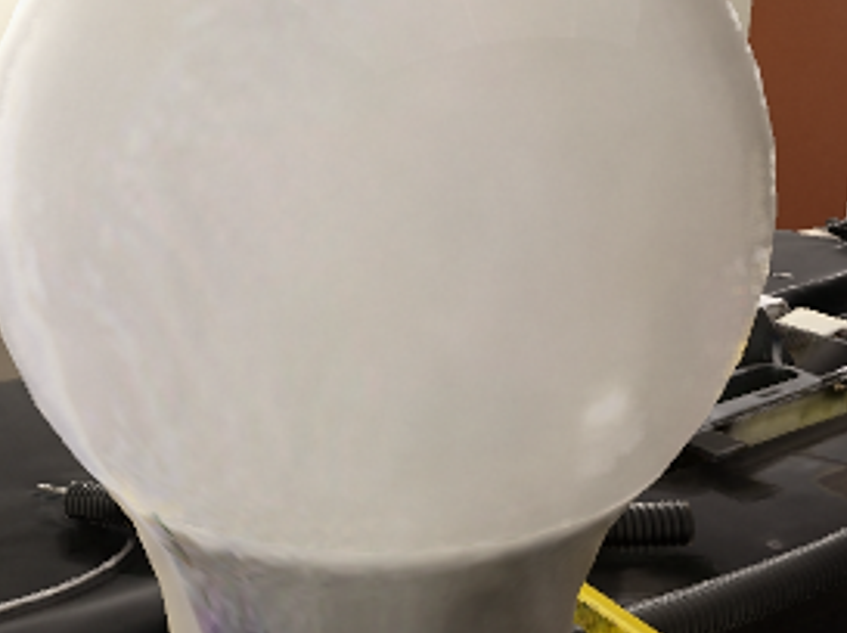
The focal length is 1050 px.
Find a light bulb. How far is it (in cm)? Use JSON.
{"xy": [501, 116], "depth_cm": 5.4}
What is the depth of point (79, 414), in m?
0.065
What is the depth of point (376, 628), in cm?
7.2
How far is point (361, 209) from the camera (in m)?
0.054
